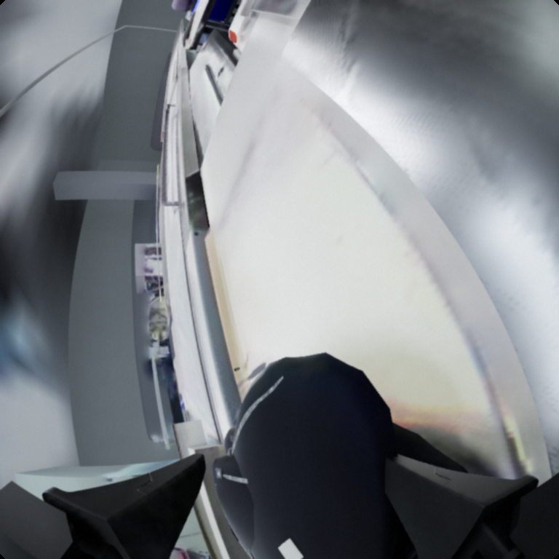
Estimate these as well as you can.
How far do you have to raise or lower the gripper, in its own frame, to point straight at point (345, 107)?
Answer:
up by 21.6 centimetres
Point (345, 107): left or right of the hand?
Answer:
right
How far off is point (280, 488) from the hand's fingertips?
Answer:
6.4 centimetres
How much more must the gripper move forward for its fingers to be level with point (274, 451)?
Answer:
4.8 centimetres
How far left or right of the fingertips is point (274, 451)?
Answer:
left by 1.0 centimetres
Given the gripper's current pointing direction, how far ahead of the fingertips is point (345, 107)?
Answer:
6.9 centimetres
